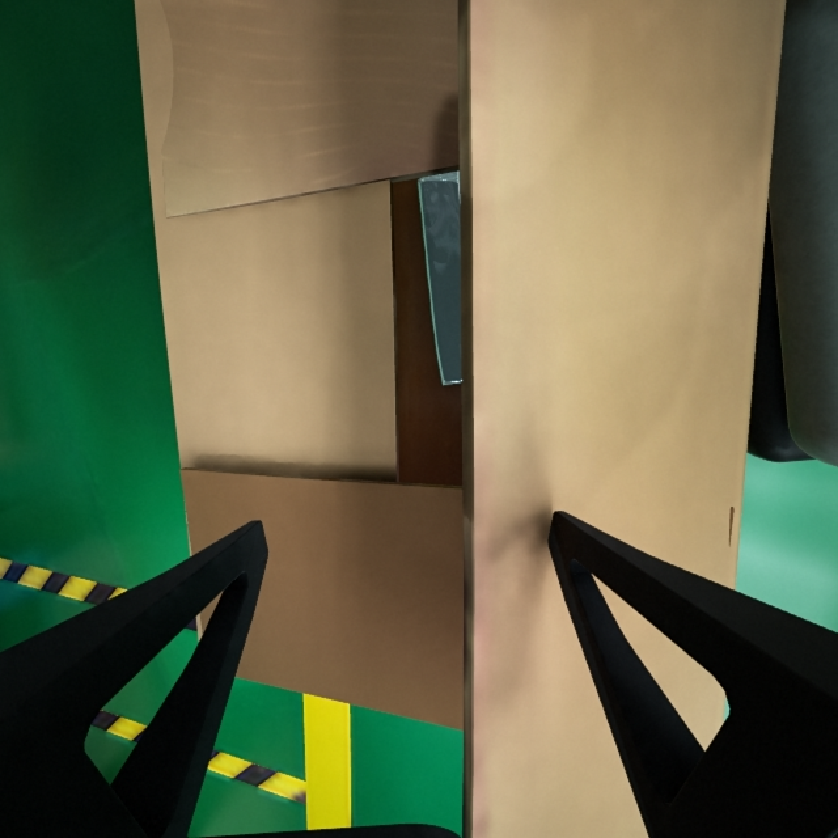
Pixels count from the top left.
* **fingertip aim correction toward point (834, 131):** 33 centimetres right and 16 centimetres up.
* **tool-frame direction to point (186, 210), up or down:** Up.
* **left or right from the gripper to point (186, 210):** Left.
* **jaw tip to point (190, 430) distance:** 25 centimetres.
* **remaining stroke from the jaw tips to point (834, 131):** 23 centimetres.
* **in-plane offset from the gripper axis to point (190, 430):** 17 centimetres left and 5 centimetres down.
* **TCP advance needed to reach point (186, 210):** 22 centimetres.
